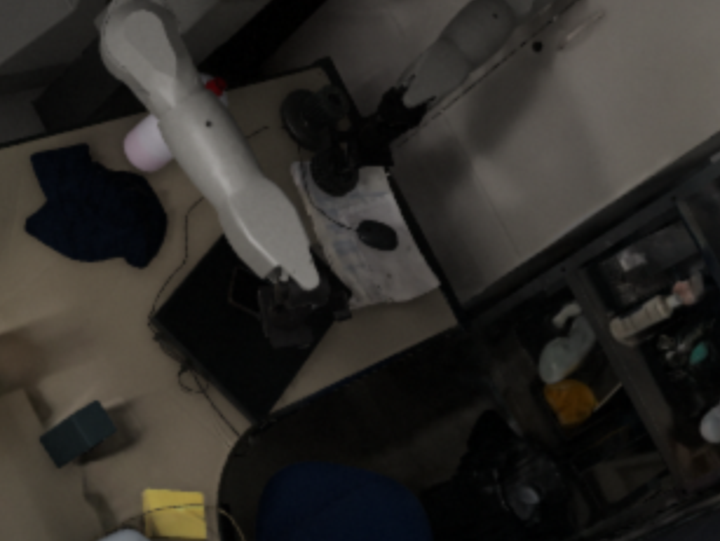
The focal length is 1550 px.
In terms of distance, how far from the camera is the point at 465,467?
145.19 inches

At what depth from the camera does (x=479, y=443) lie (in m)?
3.700

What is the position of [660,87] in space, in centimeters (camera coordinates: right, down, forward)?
(62.2, -37.9, 322.2)

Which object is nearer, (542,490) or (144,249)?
(144,249)

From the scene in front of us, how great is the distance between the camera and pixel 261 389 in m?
2.645

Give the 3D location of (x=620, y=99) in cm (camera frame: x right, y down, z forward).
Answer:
(55.1, -36.2, 329.2)

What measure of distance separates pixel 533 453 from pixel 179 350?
4.439 feet

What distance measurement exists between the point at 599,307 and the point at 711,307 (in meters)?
0.357

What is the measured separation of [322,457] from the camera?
3674 millimetres

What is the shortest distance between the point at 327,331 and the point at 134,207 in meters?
0.435

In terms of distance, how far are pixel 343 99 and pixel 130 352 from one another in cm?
72.4

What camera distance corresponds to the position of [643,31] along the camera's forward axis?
10.545 feet

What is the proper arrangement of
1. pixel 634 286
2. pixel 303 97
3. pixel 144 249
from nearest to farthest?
pixel 144 249, pixel 303 97, pixel 634 286

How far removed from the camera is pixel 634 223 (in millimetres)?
3404

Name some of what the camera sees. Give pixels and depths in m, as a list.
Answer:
- blue office chair (329, 523): 2.928 m
- dark blue cloth (130, 209): 2.586 m
- dark grey ridged cylinder (320, 111): 2.944 m
- white cabinet door (650, 87): 3.237 m

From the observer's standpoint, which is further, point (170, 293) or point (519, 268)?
point (519, 268)

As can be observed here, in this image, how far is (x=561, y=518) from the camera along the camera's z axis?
11.945ft

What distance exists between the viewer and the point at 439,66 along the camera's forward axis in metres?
2.795
